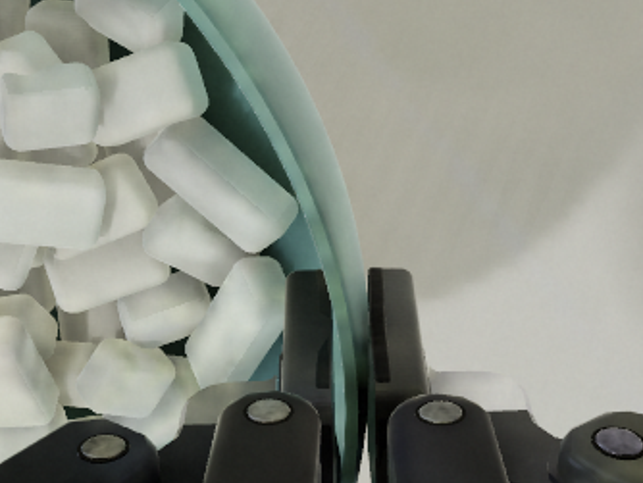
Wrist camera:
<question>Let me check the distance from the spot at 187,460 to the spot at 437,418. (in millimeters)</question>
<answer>29 millimetres.</answer>
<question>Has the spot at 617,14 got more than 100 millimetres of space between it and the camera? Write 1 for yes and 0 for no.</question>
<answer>1</answer>
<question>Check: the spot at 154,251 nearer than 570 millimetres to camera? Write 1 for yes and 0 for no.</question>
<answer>1</answer>
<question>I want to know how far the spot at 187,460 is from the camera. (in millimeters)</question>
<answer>159 millimetres.</answer>
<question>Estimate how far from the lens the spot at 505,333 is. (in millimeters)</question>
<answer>321 millimetres.</answer>
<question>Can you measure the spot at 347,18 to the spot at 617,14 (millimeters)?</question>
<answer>57 millimetres.</answer>
